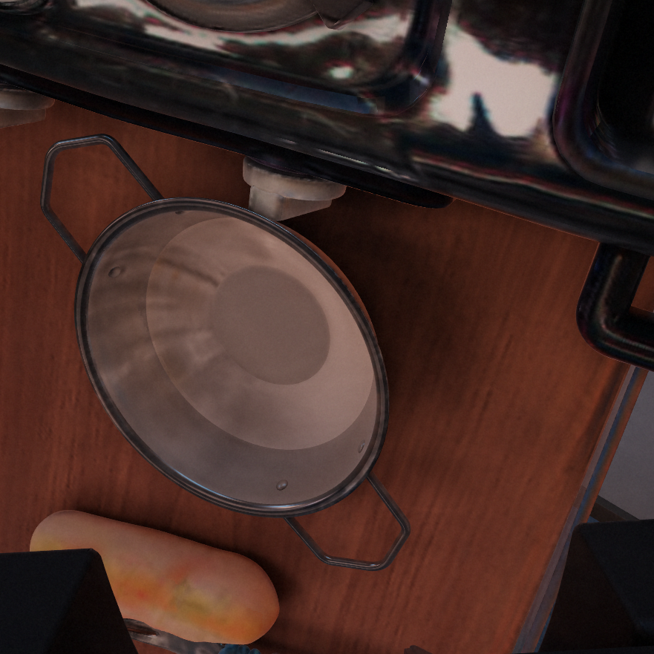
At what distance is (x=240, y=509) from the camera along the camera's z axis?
0.224 meters

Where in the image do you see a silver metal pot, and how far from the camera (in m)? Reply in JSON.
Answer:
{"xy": [247, 366], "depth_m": 0.239}

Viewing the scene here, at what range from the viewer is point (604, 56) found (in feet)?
0.505

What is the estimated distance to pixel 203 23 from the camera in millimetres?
156

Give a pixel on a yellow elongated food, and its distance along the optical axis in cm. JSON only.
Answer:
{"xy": [151, 594], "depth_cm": 25.7}

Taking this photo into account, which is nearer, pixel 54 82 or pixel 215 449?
pixel 54 82

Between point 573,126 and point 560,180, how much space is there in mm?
11

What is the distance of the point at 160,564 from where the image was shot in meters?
0.260

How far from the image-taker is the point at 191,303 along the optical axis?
234mm

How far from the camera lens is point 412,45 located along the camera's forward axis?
14.8cm

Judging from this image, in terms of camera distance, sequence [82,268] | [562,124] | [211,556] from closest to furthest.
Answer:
[562,124] < [82,268] < [211,556]

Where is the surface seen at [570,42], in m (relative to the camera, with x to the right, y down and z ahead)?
(0.044, -0.052, 0.134)

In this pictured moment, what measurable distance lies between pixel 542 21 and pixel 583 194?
0.033 m

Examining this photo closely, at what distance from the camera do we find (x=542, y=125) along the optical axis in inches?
5.53

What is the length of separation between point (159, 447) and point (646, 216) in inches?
6.24

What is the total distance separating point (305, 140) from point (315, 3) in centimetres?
2.8

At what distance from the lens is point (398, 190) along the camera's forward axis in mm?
163

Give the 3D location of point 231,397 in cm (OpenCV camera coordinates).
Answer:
(-3.1, 2.3, 24.2)

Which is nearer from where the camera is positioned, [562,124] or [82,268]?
[562,124]
